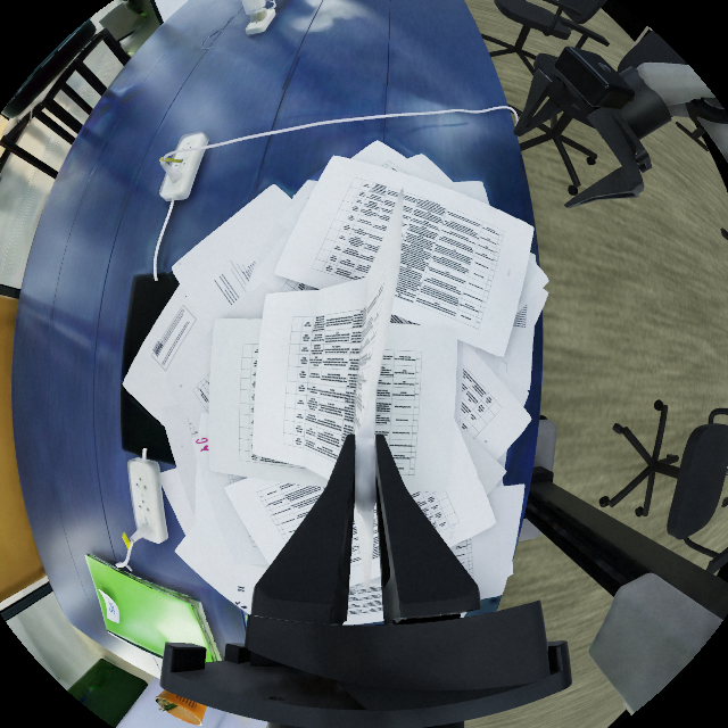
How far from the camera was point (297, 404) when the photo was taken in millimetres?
358

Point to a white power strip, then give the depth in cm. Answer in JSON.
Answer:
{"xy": [190, 160], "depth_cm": 38.7}

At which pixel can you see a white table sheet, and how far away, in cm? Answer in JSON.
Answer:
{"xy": [493, 419], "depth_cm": 37.8}

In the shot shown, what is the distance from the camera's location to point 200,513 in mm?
383

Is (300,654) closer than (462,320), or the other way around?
(300,654)

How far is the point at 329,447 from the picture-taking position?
1.038ft

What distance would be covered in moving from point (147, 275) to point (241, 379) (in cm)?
25.7

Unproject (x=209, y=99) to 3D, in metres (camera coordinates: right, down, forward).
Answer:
(-0.331, -0.568, 0.417)

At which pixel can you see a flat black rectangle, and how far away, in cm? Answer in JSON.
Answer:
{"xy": [145, 290], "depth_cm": 39.8}

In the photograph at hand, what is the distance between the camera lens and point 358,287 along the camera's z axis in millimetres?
309

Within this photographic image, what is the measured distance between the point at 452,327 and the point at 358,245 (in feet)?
0.54

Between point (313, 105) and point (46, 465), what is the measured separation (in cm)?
95.2

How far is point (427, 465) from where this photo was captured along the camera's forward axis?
37.0 centimetres

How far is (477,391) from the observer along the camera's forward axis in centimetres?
37.9

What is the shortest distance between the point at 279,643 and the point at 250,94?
73.9cm

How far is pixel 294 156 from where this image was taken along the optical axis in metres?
0.40

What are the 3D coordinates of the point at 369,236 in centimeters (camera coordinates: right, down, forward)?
(0.7, -17.3, 38.7)

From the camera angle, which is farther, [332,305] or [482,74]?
[482,74]

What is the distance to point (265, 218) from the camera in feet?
1.31

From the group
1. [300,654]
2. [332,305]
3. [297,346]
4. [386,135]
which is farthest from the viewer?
[386,135]
